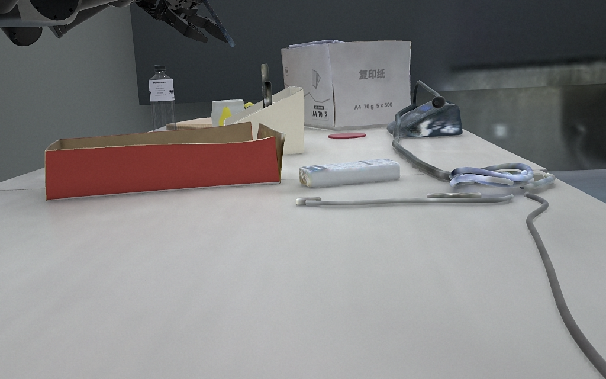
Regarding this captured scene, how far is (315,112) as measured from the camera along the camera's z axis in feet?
5.840

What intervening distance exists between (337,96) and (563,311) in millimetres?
1318

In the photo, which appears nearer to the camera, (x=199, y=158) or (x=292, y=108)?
(x=199, y=158)

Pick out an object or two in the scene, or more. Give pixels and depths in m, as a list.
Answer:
- conference microphone [418,124]: 1.449 m
- dark grey cable [567,314]: 0.396 m
- cardboard tray [252,161]: 0.941 m
- clear water bottle [165,102]: 1.764 m
- pen [213,14]: 1.370 m

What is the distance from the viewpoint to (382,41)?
1.704 m

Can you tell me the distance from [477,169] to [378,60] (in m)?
0.981

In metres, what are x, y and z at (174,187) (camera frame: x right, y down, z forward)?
(-0.182, -0.003, 0.924)

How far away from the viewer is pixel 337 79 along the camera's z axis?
1679mm

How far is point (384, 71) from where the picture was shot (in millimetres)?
1731

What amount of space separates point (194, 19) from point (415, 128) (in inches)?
24.77

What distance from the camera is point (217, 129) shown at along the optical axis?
1142mm

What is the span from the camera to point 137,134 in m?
1.109

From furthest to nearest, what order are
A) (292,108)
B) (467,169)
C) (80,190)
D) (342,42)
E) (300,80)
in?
(300,80) > (342,42) > (292,108) > (80,190) > (467,169)

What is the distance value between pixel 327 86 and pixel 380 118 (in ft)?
0.556

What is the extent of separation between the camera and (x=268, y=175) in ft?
3.082

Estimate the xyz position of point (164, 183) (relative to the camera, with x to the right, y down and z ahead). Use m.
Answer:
(-0.197, -0.009, 0.920)

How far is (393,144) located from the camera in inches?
50.30
